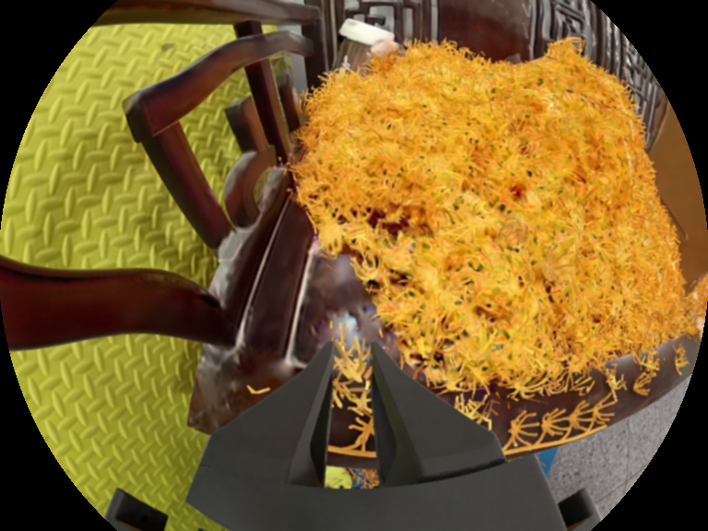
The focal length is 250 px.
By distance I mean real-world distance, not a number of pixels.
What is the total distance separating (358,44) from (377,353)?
40.6 centimetres

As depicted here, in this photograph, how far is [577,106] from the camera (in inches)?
4.50

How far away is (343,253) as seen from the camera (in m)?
0.213

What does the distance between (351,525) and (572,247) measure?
0.637ft

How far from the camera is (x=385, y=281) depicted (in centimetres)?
18.7

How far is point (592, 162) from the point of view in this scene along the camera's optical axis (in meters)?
0.119

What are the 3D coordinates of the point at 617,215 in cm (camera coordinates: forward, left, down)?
(11.3, -21.4, -4.1)

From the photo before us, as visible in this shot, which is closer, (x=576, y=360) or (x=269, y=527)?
(x=269, y=527)

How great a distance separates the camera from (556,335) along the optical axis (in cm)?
14.1

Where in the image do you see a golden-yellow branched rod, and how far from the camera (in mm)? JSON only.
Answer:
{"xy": [521, 449], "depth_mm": 106}

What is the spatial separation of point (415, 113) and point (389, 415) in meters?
0.219

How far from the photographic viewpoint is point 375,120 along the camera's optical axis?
208 millimetres

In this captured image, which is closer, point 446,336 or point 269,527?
point 269,527

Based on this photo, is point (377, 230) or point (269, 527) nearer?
point (269, 527)

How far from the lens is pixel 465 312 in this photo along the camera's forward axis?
0.154m

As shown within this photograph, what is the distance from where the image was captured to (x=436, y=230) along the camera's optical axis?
0.170 meters

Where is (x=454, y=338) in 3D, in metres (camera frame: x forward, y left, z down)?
(0.151, -0.068, 0.049)
